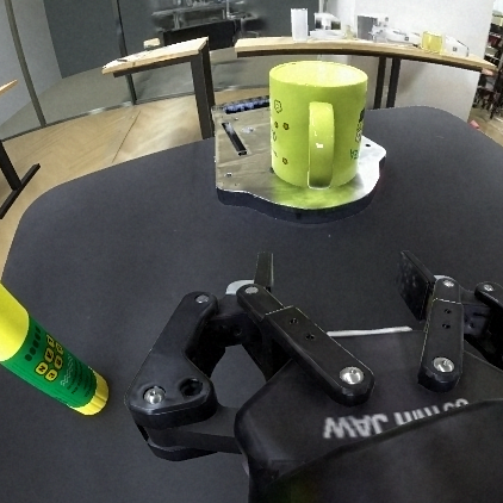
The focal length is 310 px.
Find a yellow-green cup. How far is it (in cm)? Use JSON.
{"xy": [315, 147], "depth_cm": 20.7}
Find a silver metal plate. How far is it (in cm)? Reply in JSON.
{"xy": [252, 174], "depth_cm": 29.2}
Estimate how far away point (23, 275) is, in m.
0.226
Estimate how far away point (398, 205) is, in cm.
28.7
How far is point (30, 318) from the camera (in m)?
0.108
